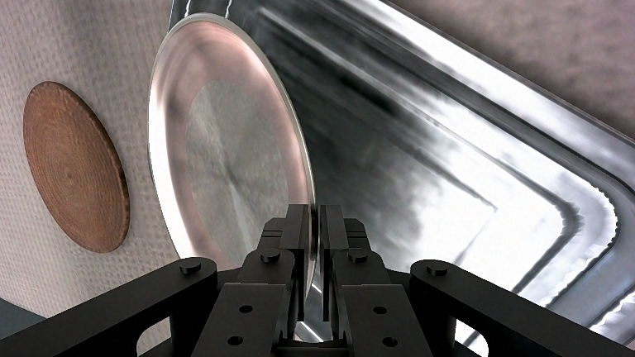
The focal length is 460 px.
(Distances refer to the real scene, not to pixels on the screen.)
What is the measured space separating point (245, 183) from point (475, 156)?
99mm

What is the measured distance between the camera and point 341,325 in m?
0.09

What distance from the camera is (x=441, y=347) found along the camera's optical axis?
0.11 meters

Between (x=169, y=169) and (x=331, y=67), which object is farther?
(x=169, y=169)

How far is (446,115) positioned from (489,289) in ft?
0.37

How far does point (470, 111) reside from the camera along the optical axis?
0.19 metres

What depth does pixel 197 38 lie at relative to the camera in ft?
0.65

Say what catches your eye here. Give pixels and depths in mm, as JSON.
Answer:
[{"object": "brown round woven coaster", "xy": [51, 114], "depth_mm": 391}]

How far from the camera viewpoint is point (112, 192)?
0.37 metres

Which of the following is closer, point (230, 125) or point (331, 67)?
point (230, 125)

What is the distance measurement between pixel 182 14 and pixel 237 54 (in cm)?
8.7

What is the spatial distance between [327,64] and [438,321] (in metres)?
0.15

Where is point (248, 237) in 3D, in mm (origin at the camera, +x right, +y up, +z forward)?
(-31, -27, 209)

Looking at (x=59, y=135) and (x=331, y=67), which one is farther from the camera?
(x=59, y=135)

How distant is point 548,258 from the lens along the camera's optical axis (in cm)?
19.2

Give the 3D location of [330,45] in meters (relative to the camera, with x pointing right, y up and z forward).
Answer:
(0.006, 0.064, 0.222)

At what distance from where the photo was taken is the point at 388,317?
0.264 ft

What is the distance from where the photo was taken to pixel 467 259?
8.38 inches
